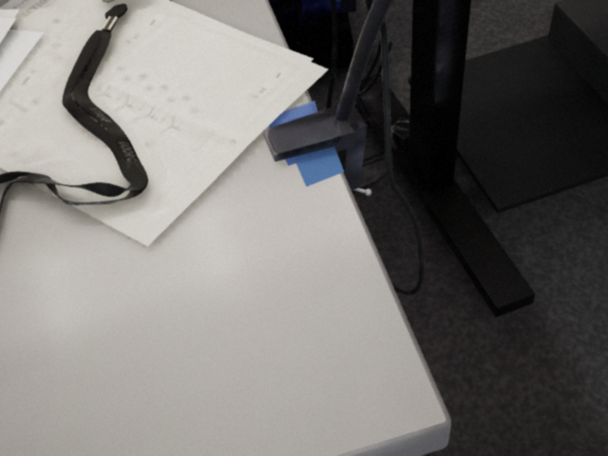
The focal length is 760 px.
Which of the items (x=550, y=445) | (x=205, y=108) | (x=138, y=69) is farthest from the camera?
(x=550, y=445)

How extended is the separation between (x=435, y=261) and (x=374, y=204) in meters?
0.175

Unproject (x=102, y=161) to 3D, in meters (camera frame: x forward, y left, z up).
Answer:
(0.543, 0.144, 0.047)

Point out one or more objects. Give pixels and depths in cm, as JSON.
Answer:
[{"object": "black lanyard ribbon", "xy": [135, 178], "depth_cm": 52.1}]

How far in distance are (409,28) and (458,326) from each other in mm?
818

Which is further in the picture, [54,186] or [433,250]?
[433,250]

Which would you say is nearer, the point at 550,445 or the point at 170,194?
the point at 170,194

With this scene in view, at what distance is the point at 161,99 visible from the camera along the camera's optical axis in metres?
0.579

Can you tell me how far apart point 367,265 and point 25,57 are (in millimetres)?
348

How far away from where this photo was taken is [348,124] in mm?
534

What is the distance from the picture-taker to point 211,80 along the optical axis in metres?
0.588

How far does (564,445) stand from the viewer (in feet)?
3.736

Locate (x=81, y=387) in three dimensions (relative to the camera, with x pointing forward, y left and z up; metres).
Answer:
(0.435, 0.128, -0.091)

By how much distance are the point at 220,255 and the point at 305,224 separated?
2.29 inches

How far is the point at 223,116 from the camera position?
560 millimetres

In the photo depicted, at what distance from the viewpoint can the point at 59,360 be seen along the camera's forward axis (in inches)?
17.61

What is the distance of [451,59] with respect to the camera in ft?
3.768

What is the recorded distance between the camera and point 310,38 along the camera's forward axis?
5.510 ft
